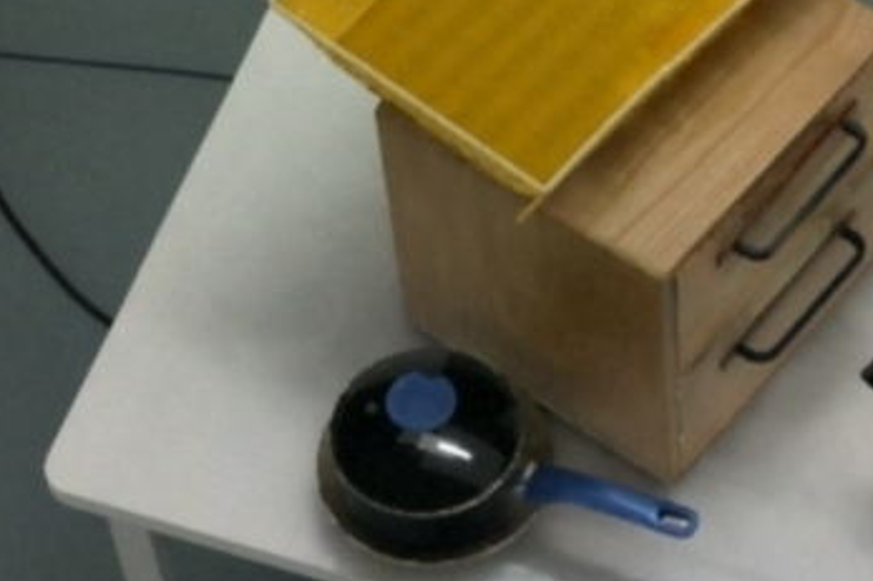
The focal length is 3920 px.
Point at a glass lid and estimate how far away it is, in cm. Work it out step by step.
Location: (381, 423)
Edges: (329, 448), (520, 416)
Size in pixels = √((520 - 329)² + (448 - 416)²) = 194 px
True size ≈ 17.1 cm
Distance = focal length · true size / size in pixels = 3920 · 17.1 / 194 = 345.5 cm
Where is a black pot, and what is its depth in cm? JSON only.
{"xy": [584, 491], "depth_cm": 342.5}
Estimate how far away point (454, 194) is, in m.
3.419
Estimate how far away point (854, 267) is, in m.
3.514
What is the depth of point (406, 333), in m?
3.660
